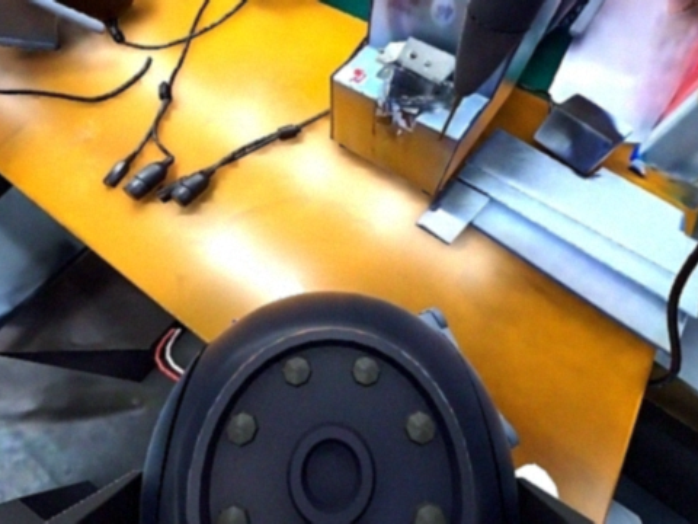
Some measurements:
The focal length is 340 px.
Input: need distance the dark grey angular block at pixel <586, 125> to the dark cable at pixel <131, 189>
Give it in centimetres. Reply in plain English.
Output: I'd say 42.7 cm.
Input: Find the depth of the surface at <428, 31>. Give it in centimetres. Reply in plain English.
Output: The surface at <428, 31> sits about 26.9 cm away.
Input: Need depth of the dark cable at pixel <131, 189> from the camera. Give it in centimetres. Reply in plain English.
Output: The depth is 30.1 cm.
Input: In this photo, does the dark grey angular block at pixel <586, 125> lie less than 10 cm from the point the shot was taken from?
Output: nope
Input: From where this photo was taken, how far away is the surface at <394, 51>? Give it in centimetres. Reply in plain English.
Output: 27.2 cm.
